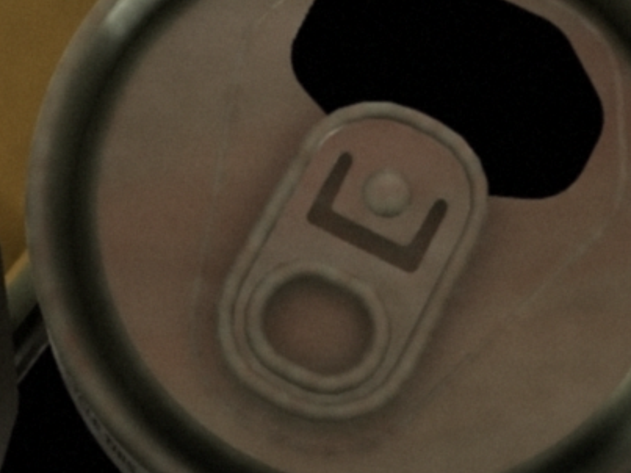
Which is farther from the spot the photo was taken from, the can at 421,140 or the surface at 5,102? The surface at 5,102
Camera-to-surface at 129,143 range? 4 inches
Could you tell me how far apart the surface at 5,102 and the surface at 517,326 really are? 17 inches
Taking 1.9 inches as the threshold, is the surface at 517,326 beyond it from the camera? Yes
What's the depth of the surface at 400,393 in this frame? 4 inches
